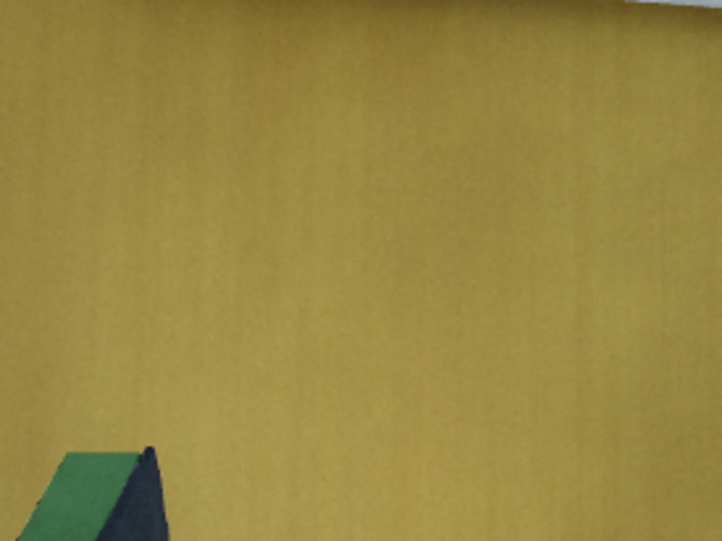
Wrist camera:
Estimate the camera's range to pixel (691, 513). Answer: 25.5 cm
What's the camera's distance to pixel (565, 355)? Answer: 25.5 cm
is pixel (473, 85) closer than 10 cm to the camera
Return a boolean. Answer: False
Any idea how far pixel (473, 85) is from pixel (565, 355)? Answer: 5.7 cm
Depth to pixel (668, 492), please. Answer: 25.5 cm
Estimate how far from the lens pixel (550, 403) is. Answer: 25.4 cm
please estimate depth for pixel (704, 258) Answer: 25.9 cm
